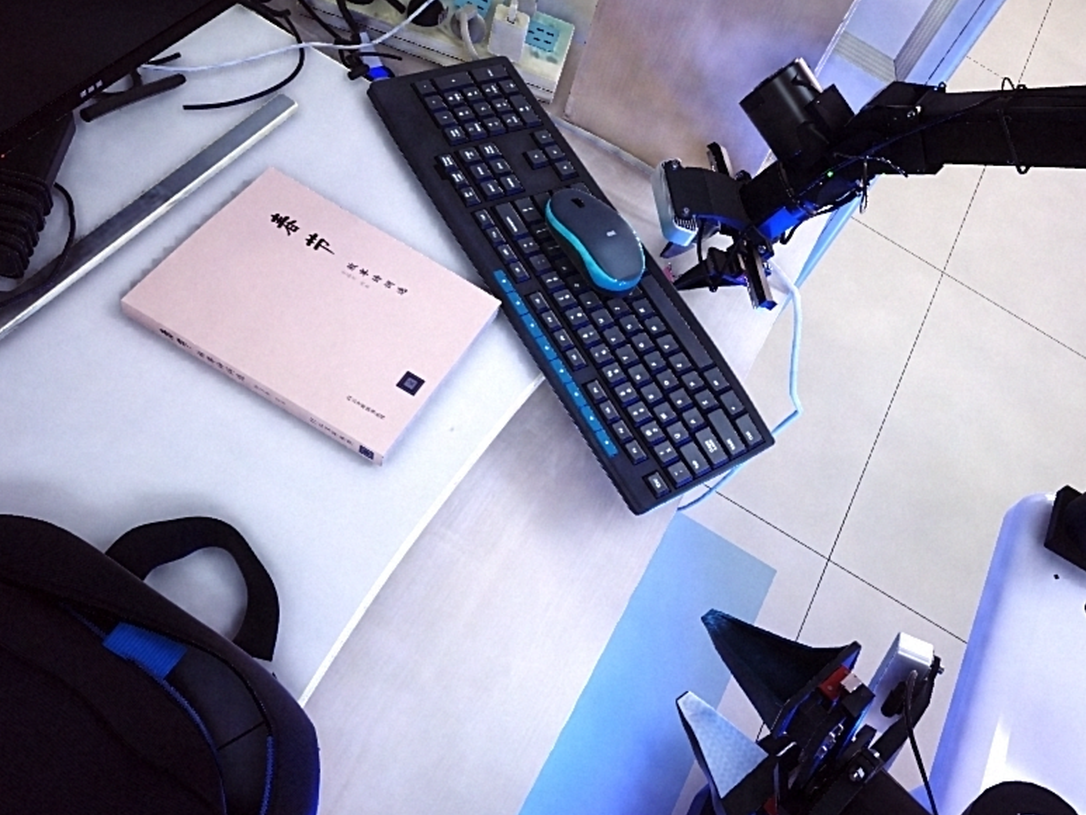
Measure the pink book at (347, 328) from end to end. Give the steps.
Actual size: about 21.4 cm
Edges: (191, 235), (442, 384)
Apparent size = sqrt((442 - 191)^2 + (384 - 235)^2) = 292 px
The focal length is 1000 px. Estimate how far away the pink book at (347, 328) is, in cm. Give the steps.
Depth = focal length * actual size / apparent size = 1000 * 21.4 / 292 = 73.3 cm
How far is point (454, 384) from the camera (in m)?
0.762
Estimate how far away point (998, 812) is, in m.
0.443
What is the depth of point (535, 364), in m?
0.795
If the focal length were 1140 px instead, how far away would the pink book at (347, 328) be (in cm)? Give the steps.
Depth = focal length * actual size / apparent size = 1140 * 21.4 / 292 = 83.5 cm
